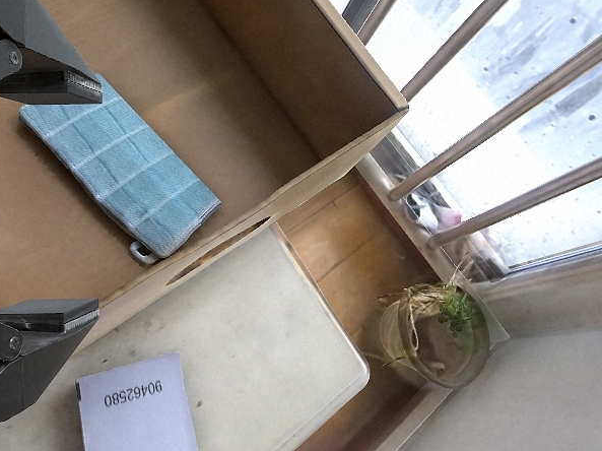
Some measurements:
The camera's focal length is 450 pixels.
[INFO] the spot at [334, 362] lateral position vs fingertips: 91 millimeters to the right
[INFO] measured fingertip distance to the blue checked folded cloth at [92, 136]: 159 millimeters
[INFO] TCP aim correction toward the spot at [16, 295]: 100 millimeters to the left / 55 millimeters down
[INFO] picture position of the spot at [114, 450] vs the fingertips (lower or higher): lower
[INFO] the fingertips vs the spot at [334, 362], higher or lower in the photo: higher
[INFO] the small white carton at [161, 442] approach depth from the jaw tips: 83 millimeters
